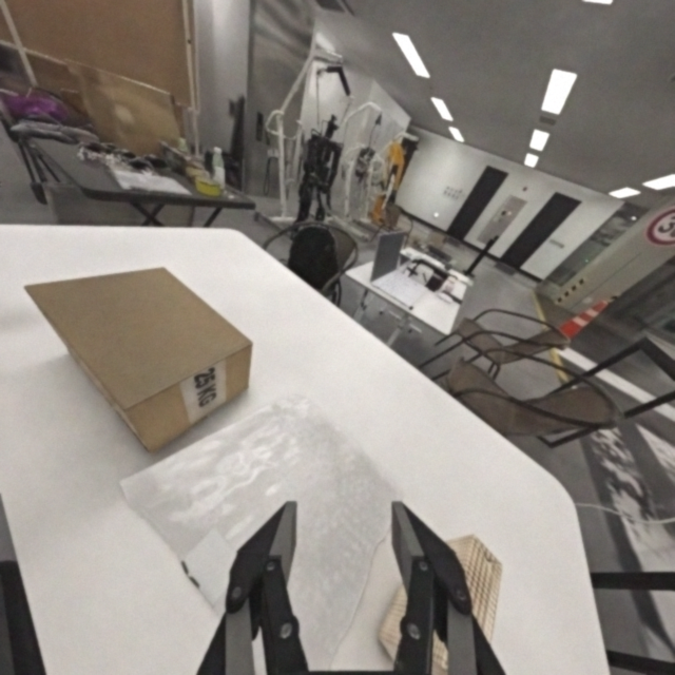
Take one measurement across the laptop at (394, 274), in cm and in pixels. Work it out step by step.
Real size: about 35.9 cm
Endpoints: (379, 235), (407, 306)
Apparent size = sqrt((407 - 379)^2 + (306 - 235)^2) = 76 px
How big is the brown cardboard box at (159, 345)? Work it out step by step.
Real size: about 23.7 cm
Endpoints: (104, 275), (211, 412)
Apparent size = sqrt((211 - 104)^2 + (412 - 275)^2) = 174 px
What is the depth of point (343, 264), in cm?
149.8
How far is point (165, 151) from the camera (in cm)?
117.2
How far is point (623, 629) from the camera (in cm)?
96.4
